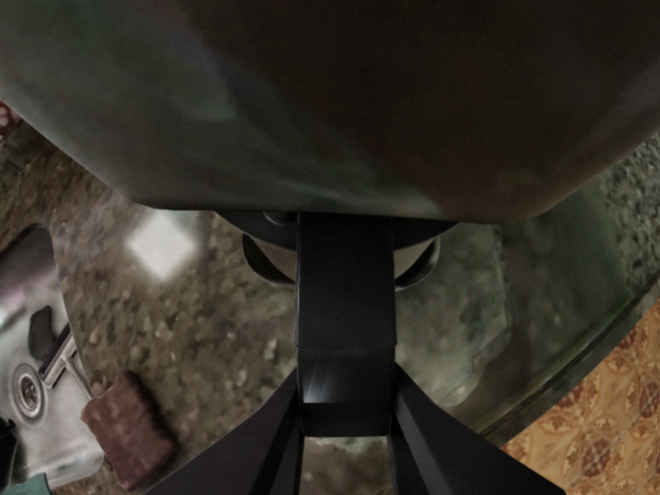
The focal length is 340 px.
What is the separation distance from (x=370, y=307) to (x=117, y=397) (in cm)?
27.8

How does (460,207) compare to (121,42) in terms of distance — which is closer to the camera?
(121,42)

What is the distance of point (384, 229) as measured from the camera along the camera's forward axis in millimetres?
93

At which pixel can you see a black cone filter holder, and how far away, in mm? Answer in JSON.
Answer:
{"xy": [1, 424], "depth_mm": 326}

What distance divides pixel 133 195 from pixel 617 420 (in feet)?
5.768

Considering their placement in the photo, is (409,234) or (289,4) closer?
(289,4)

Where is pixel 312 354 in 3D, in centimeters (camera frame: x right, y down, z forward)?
(-0.5, 2.7, 8.3)

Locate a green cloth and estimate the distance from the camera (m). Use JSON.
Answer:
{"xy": [38, 481], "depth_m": 0.225}

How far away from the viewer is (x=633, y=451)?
91.2cm

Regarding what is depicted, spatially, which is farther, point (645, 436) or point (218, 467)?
point (645, 436)

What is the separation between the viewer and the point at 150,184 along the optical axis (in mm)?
62

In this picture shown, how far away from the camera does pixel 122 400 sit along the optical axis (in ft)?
0.786

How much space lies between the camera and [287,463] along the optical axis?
0.289 feet

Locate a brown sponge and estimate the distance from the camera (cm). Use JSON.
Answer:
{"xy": [126, 411], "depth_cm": 23.7}

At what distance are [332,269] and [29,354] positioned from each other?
1.998ft

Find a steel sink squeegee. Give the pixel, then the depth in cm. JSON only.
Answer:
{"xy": [55, 359], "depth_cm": 37.4}

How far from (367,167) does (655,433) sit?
201.5cm

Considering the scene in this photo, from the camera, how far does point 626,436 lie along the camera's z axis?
3.083ft

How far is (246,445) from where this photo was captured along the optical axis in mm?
60

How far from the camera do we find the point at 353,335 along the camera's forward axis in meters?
0.083

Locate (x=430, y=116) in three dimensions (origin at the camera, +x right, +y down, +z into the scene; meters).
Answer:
(0.012, -0.016, 0.038)
